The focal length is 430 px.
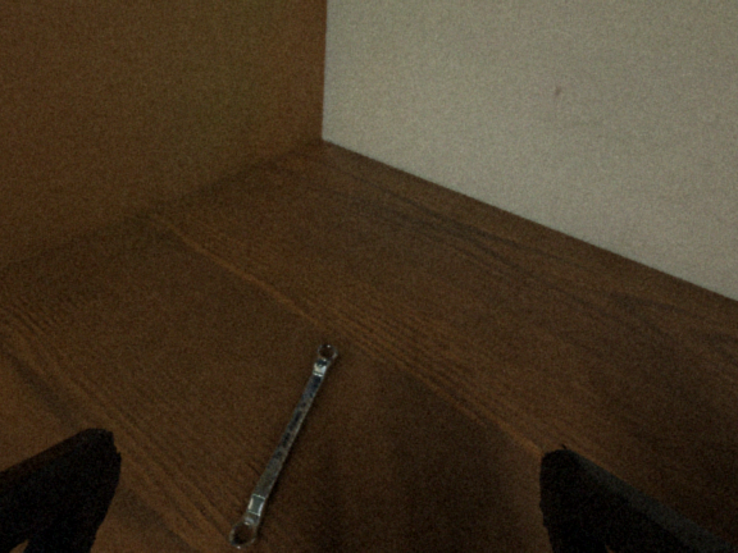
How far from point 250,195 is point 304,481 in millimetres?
396

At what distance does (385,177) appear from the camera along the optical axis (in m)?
0.663

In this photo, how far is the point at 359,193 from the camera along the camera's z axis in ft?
2.009

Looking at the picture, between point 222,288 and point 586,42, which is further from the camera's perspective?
point 586,42

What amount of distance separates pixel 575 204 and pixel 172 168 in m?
0.516

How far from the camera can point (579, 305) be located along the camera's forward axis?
47.5cm

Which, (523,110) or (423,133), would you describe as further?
(423,133)

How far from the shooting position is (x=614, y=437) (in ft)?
1.143

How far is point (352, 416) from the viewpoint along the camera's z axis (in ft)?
1.094

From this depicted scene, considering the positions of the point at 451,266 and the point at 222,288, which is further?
the point at 451,266

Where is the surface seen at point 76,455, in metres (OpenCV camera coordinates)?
(-0.051, 0.031, 0.074)

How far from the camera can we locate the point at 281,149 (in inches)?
26.54

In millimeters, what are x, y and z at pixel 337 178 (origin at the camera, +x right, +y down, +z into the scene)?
(-48, -147, 641)

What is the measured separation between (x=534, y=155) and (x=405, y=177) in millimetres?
192

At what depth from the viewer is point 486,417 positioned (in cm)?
34.8

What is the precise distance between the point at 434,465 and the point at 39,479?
0.939 feet

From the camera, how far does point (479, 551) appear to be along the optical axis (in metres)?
0.271
